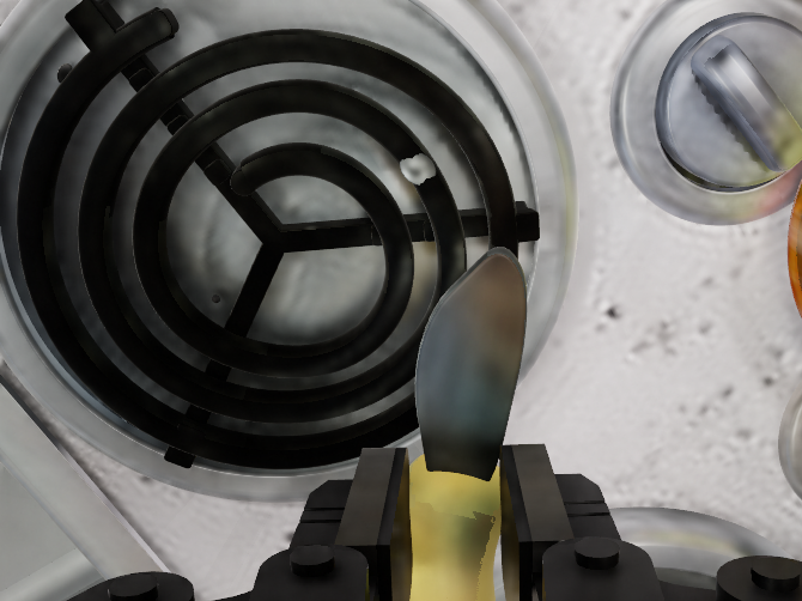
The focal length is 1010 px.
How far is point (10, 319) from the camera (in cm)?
21.8
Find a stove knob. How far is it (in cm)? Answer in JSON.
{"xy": [740, 87], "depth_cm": 20.5}
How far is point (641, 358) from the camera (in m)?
0.248
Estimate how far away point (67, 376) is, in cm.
22.8
